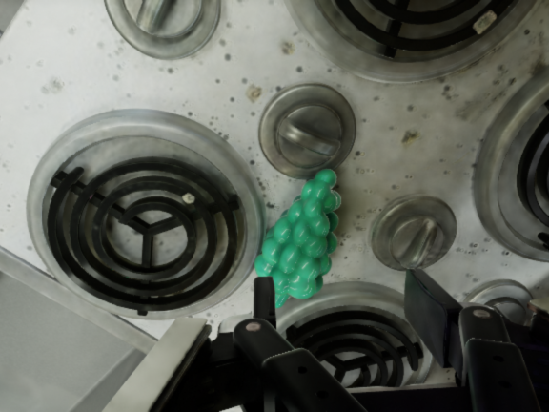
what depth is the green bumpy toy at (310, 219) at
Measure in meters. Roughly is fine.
Roughly 0.22 meters from the viewpoint.

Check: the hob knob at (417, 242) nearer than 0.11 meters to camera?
No.

